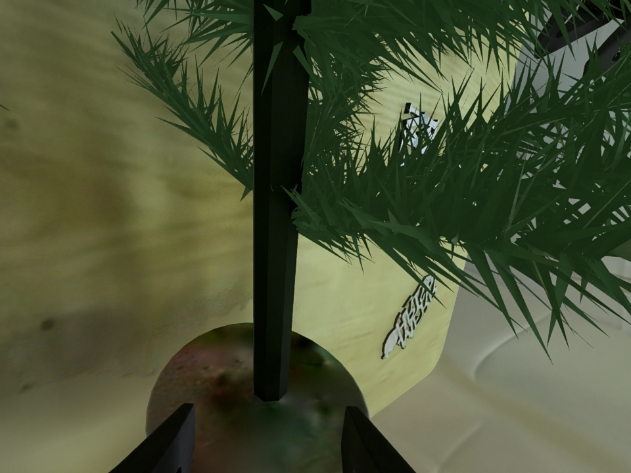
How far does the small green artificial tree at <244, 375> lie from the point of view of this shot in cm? 14 cm
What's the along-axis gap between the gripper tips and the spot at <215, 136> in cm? 3 cm
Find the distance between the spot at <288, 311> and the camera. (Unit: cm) 11 cm
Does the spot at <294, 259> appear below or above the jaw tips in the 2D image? above
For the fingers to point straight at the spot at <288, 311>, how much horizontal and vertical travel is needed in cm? right 1 cm, up 3 cm
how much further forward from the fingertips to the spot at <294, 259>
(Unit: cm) 1 cm
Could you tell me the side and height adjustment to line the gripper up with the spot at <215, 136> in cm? left 2 cm, up 7 cm
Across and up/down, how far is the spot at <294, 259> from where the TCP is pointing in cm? right 1 cm, up 4 cm
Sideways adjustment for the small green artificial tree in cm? left 1 cm
